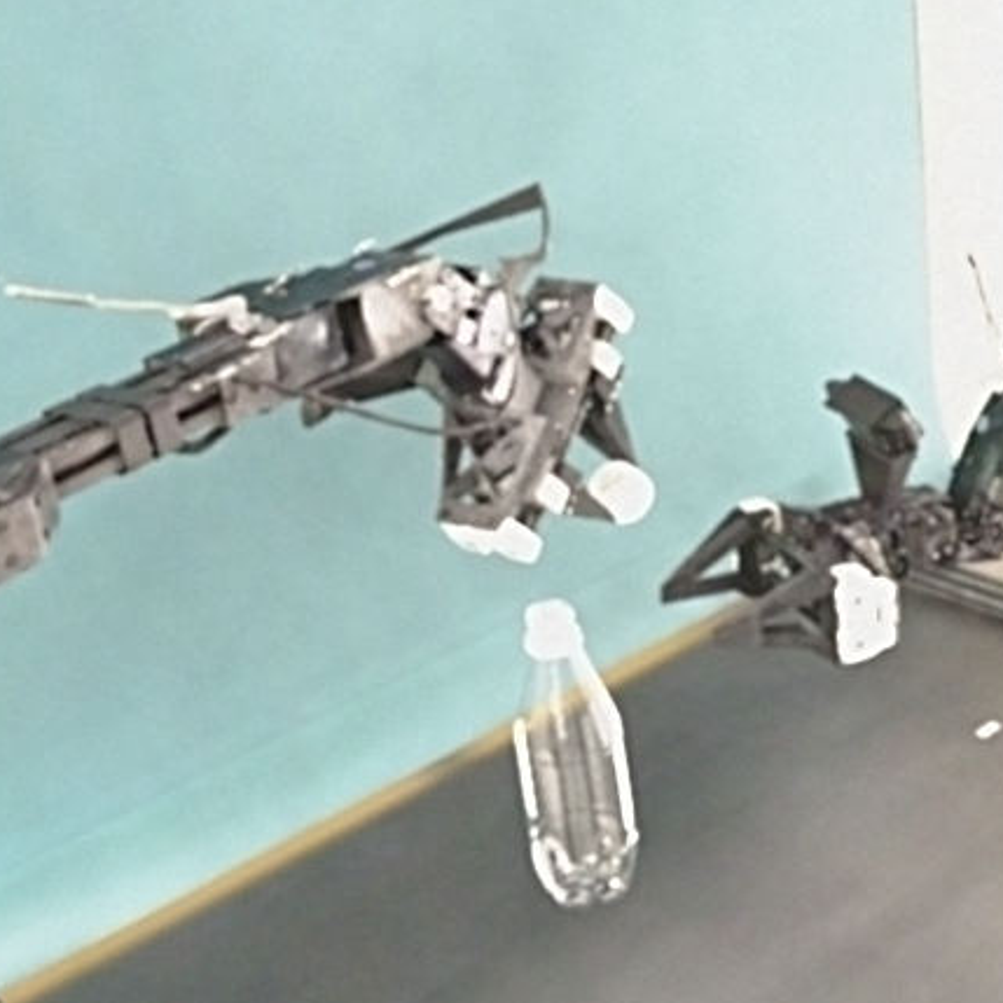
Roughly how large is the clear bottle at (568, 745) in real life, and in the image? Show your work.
Real size ≈ 19.6 cm
Edges: (546, 603), (593, 899)
Size in the image = √((593 - 546)² + (899 - 603)²) = 300 px
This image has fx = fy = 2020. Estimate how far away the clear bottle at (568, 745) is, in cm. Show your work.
Depth = focal length × real size / size in the image = 2020 × 19.6 / 300 = 132.0 cm
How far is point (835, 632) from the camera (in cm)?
124.0
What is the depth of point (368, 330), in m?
0.94
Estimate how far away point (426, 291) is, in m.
0.97
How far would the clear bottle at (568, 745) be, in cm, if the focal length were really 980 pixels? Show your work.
Depth = focal length × real size / size in the image = 980 × 19.6 / 300 = 64.0 cm
